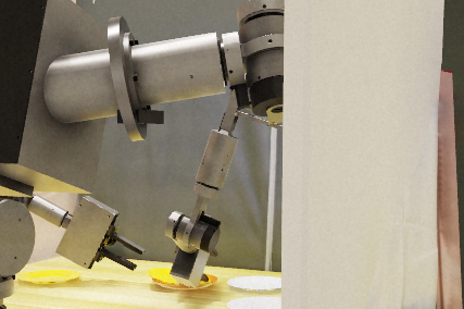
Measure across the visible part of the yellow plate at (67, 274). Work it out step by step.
Physical size: about 14.3 cm
Edges: (17, 276), (79, 276)
Apparent size = 79 - 17 = 62 px
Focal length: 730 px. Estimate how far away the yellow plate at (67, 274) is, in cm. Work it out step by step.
Distance from the camera = focal length * physical size / apparent size = 730 * 14.3 / 62 = 168.4 cm
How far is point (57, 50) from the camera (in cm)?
97.7
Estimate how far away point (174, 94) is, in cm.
97.9
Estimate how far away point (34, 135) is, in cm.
94.5
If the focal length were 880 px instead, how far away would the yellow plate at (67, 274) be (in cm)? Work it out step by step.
Distance from the camera = focal length * physical size / apparent size = 880 * 14.3 / 62 = 203.0 cm
